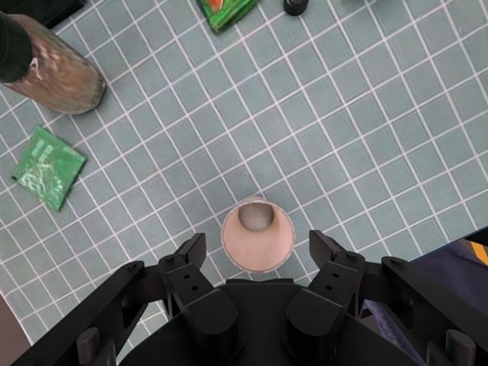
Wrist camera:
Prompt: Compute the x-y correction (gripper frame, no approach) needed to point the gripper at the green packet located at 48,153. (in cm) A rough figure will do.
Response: 30 centimetres left; 8 centimetres up

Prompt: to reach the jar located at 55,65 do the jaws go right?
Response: nope

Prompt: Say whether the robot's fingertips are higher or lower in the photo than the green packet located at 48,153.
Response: lower

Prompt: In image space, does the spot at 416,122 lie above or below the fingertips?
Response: above

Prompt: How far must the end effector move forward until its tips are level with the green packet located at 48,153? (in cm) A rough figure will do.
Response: 9 centimetres

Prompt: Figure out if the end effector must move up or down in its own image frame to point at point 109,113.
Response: up

